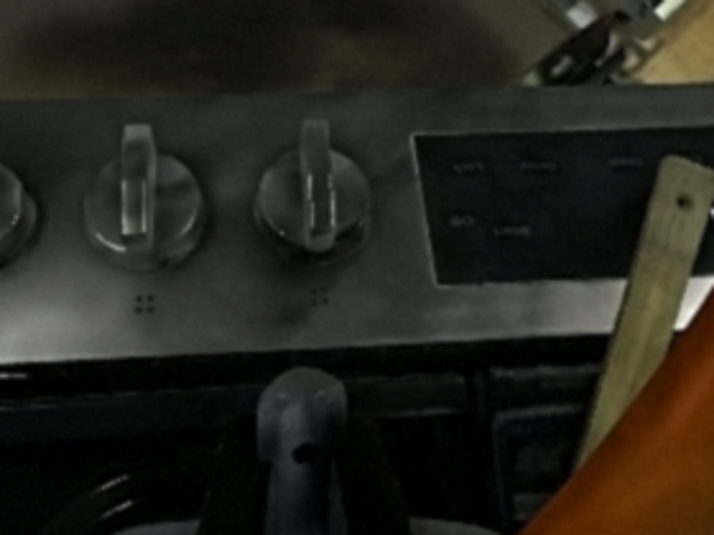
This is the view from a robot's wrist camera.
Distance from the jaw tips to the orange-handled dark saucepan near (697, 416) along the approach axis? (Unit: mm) 38 millimeters
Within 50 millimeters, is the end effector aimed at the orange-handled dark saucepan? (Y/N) N
